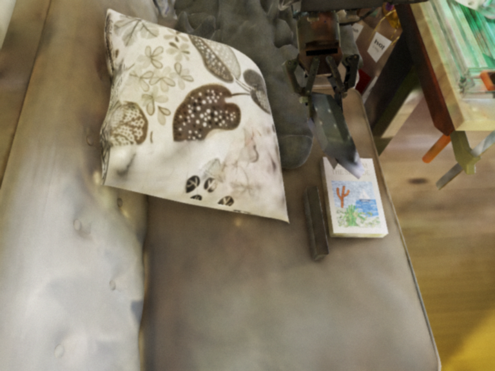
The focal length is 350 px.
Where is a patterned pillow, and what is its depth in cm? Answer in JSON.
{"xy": [184, 130], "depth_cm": 63.6}
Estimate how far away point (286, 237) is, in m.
0.791
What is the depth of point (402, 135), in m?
1.503
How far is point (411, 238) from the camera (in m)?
1.296
